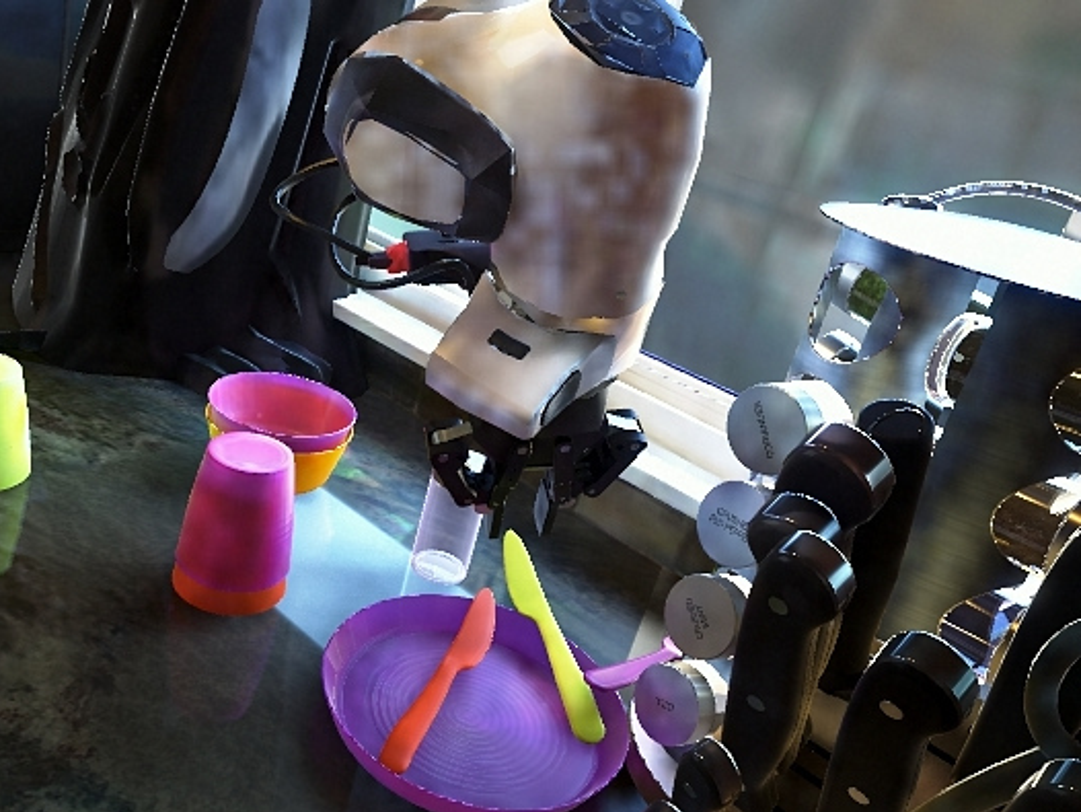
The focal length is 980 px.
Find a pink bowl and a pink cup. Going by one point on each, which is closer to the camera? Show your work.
Pink bowl: pixel (270, 395), depth ≈ 84.4 cm
Pink cup: pixel (233, 527), depth ≈ 60.9 cm
Comparison: 60.9 < 84.4
Closer to the camera: pink cup
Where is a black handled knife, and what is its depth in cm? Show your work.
Pixel: (847, 471)
Edges: (795, 446), (875, 513)
Size in the image = √((875 − 795)² + (513 − 446)²) = 104 px
Actual size ≈ 2.4 cm
Distance from the camera = focal length × actual size / size in the image = 980 × 2.4 / 104 = 22.6 cm
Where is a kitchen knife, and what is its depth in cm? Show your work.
Pixel: (892, 730)
Edges: (847, 710), (922, 758)
Size in the image = √((922 − 847)² + (758 − 710)²) = 89 px
Actual size ≈ 2.0 cm
Distance from the camera = focal length × actual size / size in the image = 980 × 2.0 / 89 = 22.0 cm
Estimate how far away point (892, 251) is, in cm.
43.7
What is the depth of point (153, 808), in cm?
48.3
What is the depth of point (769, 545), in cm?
24.3
